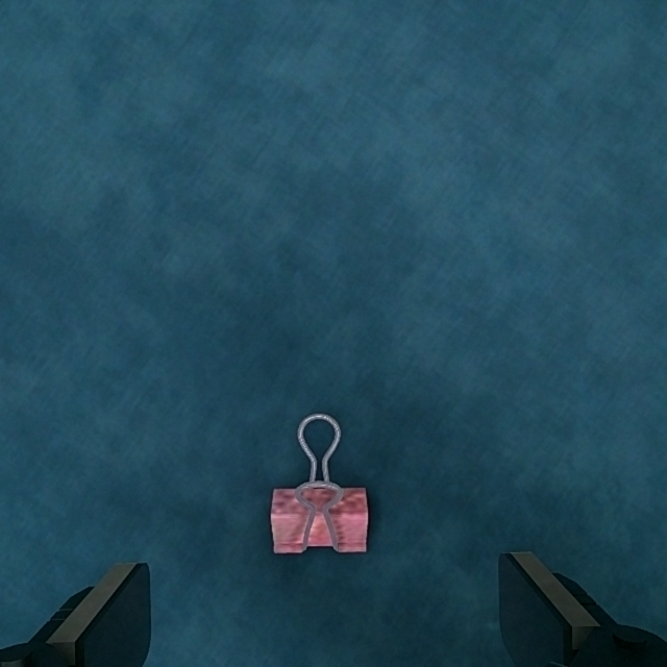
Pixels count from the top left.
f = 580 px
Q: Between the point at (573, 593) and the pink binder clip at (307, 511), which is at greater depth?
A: the pink binder clip at (307, 511)
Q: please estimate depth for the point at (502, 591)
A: approx. 13.6 centimeters
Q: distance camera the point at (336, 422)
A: approx. 19.9 centimeters
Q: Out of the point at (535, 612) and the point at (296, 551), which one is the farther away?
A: the point at (296, 551)
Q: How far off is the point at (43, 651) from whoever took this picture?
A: approx. 9.5 centimeters
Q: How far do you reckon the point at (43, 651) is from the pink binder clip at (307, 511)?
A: approx. 10.2 centimeters
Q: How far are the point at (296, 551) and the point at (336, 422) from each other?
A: approx. 4.5 centimeters
